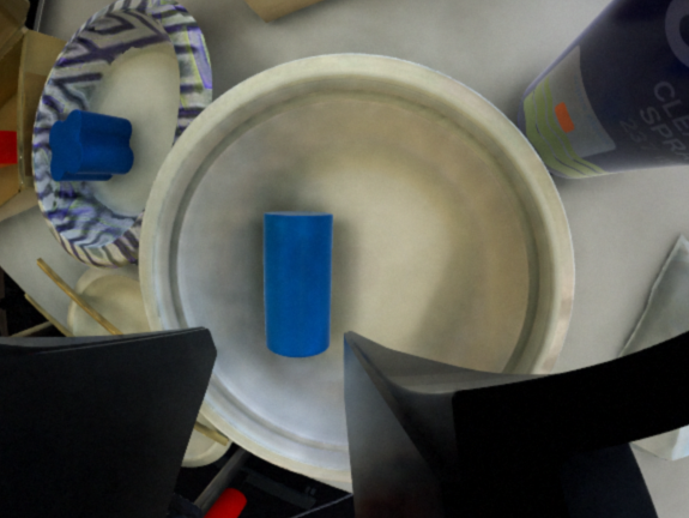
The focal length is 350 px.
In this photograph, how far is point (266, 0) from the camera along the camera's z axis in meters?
0.13

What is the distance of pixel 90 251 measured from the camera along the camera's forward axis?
14.7cm

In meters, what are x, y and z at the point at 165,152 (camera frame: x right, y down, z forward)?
(-0.100, -0.059, 0.171)

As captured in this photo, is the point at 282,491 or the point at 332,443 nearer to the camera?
the point at 332,443

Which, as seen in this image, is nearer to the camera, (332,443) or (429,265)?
(332,443)

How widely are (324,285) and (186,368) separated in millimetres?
73

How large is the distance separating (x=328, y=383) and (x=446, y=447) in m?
0.15

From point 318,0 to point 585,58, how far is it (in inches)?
5.19

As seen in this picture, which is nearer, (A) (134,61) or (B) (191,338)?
(B) (191,338)

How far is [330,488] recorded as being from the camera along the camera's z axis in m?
1.11

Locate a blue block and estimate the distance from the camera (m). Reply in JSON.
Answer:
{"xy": [308, 325], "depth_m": 0.140}

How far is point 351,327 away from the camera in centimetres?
16.4

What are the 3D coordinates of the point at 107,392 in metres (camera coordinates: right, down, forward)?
(-0.040, 0.023, 0.046)

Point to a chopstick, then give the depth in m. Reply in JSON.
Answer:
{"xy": [92, 314], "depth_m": 0.180}

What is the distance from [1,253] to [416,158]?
39.2cm

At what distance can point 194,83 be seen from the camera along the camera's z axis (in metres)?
0.12

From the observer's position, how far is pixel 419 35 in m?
0.14

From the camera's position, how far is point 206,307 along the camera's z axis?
0.467ft

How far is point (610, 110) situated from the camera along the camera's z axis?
0.211 ft
